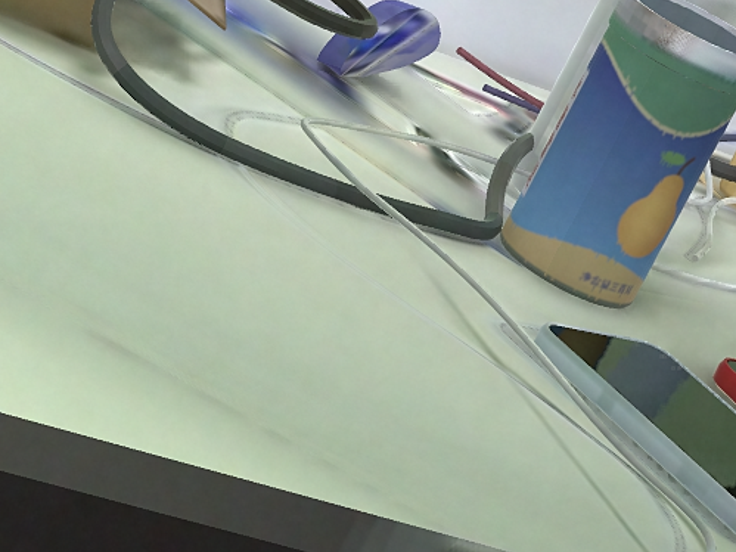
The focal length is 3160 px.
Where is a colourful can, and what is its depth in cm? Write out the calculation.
Pixel: (658, 135)
Edges: (556, 286), (667, 76)
Size in pixels = √((667 − 556)² + (286 − 76)²) = 238 px
Physical size ≈ 9.9 cm
Depth = focal length × physical size ÷ size in pixels = 3160 × 9.9 ÷ 238 = 131.4 cm
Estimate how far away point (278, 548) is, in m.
1.674
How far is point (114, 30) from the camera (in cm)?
136.4
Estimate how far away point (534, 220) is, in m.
1.307
